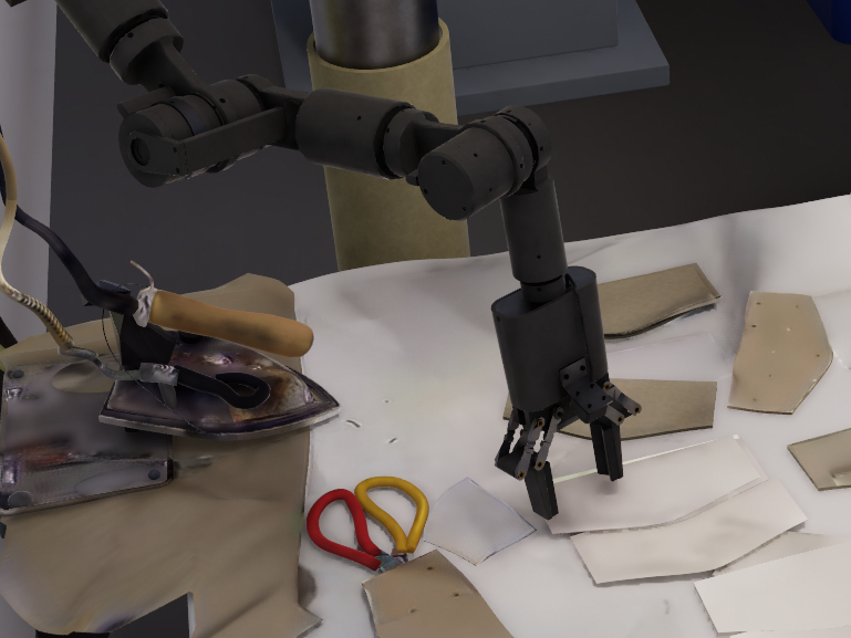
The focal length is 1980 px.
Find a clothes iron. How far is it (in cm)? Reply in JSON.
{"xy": [214, 385], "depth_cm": 182.7}
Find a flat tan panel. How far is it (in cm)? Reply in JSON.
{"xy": [775, 335], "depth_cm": 195.8}
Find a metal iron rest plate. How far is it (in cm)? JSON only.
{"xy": [52, 436], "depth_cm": 189.4}
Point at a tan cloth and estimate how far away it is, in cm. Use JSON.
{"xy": [100, 584], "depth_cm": 177.5}
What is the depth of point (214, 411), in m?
1.858
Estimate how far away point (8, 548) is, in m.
1.789
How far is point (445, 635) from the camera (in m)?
1.640
